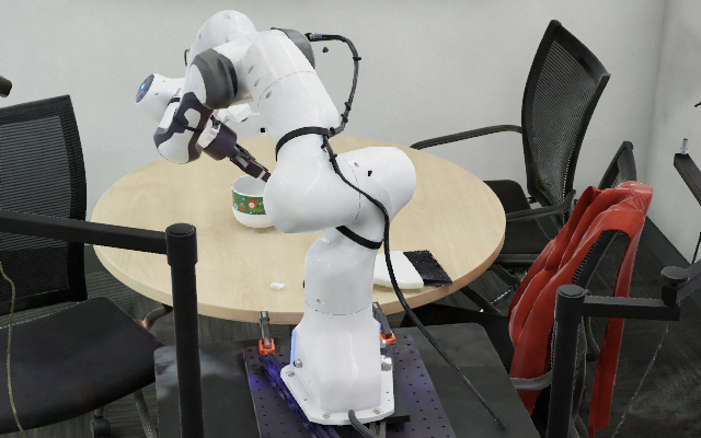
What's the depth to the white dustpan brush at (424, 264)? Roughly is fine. About 8 ft.
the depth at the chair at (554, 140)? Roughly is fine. About 11 ft.
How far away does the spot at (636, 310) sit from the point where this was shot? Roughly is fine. About 6 ft.
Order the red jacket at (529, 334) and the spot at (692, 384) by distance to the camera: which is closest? The red jacket at (529, 334).
